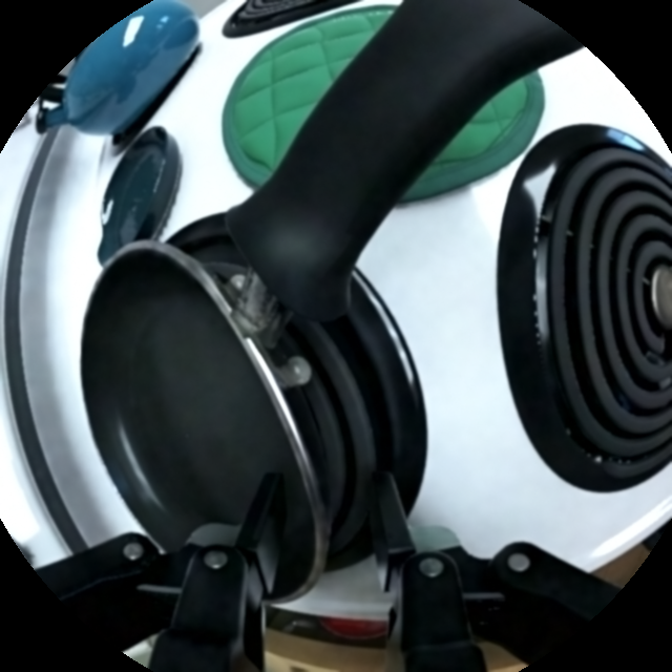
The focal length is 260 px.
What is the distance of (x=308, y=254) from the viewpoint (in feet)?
0.131

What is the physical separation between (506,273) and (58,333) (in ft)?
1.268

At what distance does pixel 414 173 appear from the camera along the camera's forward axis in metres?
0.032

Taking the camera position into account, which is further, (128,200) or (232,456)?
(128,200)

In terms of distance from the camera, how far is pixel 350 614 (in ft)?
0.373

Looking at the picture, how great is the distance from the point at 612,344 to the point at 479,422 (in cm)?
6.5

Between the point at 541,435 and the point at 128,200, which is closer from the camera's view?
the point at 541,435

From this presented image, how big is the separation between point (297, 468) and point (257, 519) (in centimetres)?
5.2

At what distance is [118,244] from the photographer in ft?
0.557

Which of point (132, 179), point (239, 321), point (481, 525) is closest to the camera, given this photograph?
point (239, 321)

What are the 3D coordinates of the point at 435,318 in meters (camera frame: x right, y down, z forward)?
(0.038, -0.007, 0.096)

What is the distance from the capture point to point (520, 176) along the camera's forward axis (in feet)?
0.247

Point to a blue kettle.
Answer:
(126, 123)

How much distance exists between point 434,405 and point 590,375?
66mm

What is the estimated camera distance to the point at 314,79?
0.095 metres

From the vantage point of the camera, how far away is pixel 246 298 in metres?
0.062

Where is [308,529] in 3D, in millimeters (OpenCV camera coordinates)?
(-13, 91, 100)

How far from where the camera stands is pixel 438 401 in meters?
0.097
